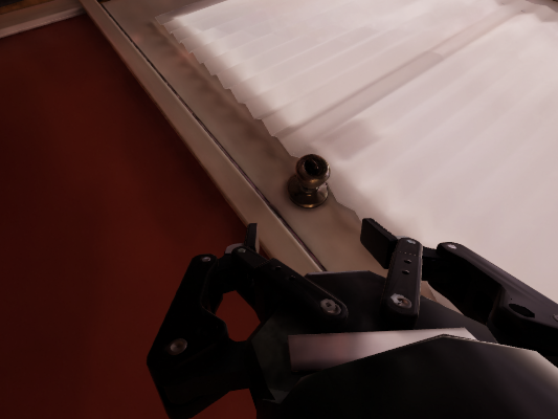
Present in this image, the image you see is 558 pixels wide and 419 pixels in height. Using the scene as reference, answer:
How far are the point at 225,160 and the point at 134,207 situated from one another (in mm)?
155

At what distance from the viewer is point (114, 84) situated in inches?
16.75

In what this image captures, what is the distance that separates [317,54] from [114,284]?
1.843ft

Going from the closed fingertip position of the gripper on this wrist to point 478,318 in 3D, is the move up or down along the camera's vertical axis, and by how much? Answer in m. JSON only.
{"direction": "down", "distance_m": 0.036}

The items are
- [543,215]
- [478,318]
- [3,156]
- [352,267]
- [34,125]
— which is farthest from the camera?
[34,125]

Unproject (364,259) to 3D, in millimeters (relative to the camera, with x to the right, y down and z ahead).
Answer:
(114, 68, 278)

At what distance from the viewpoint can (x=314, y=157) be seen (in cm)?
27.6

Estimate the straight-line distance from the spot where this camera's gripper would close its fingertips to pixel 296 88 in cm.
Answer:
34.2

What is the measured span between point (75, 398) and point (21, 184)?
33.1cm

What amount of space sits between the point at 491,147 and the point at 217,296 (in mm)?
470

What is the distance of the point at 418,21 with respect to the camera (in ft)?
1.70

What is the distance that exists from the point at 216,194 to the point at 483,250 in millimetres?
380

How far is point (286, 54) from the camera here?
0.45 metres

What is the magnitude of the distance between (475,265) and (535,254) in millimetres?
301

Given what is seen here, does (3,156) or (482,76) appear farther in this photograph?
(482,76)

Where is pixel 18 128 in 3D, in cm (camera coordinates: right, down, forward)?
(-49.4, -15.2, 36.6)

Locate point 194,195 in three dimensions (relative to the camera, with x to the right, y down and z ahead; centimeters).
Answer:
(-13.4, -2.1, 31.2)

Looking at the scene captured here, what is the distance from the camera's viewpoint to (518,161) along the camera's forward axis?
340 mm

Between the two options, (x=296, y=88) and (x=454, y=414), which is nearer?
(x=454, y=414)

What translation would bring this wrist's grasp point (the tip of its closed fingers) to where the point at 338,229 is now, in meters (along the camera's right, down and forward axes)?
(0.061, 0.016, 0.123)

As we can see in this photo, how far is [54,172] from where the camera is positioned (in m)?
0.33

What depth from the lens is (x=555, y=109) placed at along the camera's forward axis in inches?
15.79

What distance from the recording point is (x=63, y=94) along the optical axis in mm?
408

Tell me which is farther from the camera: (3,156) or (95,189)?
(3,156)

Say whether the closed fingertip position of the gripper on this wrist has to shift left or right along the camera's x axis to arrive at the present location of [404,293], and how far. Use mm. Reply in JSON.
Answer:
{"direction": "right", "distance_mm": 23}

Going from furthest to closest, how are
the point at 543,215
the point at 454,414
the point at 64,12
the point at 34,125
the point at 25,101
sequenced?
the point at 64,12, the point at 25,101, the point at 34,125, the point at 543,215, the point at 454,414

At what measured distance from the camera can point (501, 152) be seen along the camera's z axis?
0.35 m
